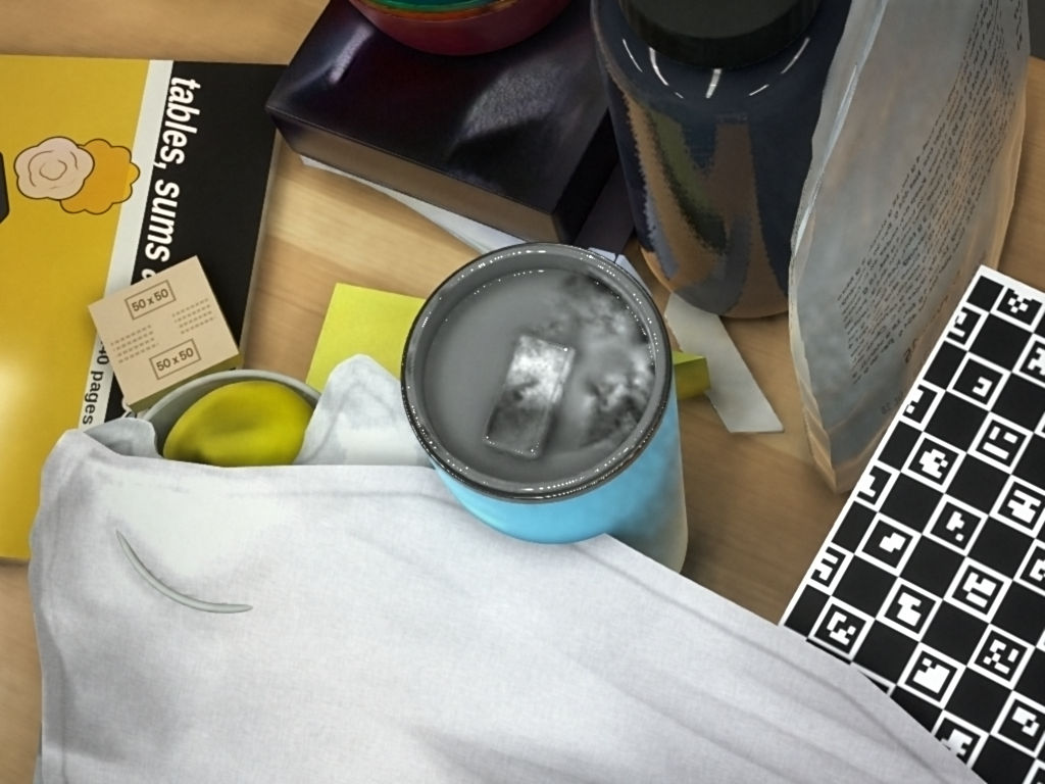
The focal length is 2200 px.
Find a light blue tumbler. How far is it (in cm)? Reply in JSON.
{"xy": [582, 391], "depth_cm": 70.2}
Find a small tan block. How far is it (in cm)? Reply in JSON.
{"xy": [170, 339], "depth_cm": 89.5}
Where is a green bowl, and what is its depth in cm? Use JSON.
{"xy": [433, 7], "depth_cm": 82.4}
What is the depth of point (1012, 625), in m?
0.725
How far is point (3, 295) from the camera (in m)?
0.927
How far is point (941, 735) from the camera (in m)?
0.715
